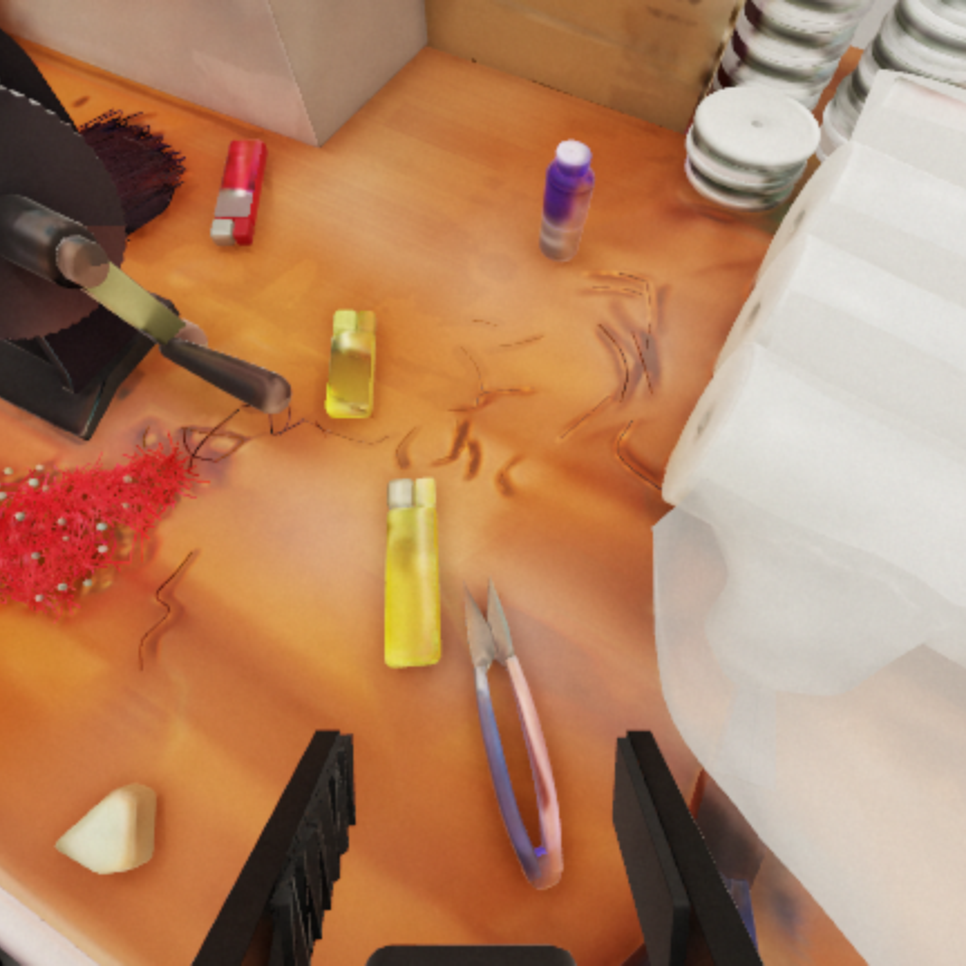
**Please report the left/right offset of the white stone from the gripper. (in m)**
0.120 m to the left

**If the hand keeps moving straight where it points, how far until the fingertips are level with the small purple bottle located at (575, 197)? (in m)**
0.149 m

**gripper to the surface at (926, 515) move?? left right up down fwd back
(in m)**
0.138 m to the right, 0.065 m up and 0.034 m forward

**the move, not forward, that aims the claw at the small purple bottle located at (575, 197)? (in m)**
0.042 m to the right and 0.190 m up

